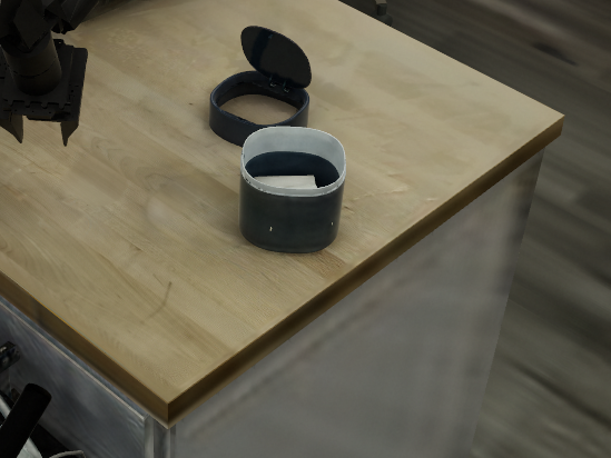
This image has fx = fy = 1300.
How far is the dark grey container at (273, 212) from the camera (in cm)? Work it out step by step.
Physical span ≈ 13.0 cm
Edge pixels: (238, 209), (340, 218)
Span in the image = √((340 − 238)² + (218 − 209)²) = 102 px
Distance = focal length × physical span / span in the image = 1300 × 13.0 / 102 = 165.7 cm
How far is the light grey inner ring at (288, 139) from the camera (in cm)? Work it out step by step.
Physical span ≈ 13.6 cm
Edge pixels: (240, 161), (346, 161)
Span in the image = 346 − 240 = 106 px
Distance = focal length × physical span / span in the image = 1300 × 13.6 / 106 = 166.8 cm
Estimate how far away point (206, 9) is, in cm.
211.3
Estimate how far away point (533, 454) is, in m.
2.514
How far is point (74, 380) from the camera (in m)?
1.552
